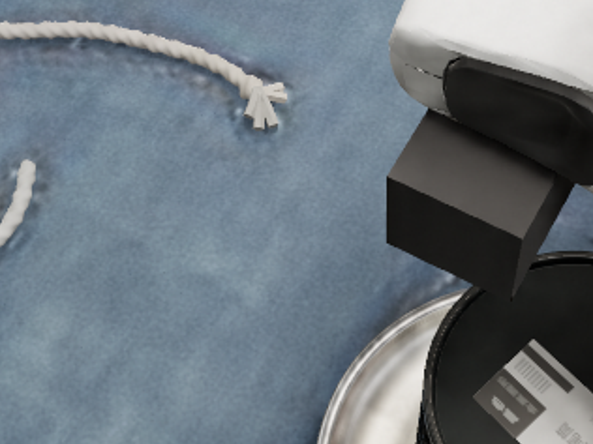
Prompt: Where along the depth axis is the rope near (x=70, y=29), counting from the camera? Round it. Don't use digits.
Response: Fifty-five centimetres.

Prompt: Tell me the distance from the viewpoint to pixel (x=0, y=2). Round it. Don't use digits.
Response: Fifty-six centimetres.

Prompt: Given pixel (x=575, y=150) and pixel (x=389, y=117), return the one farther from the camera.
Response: Pixel (x=389, y=117).

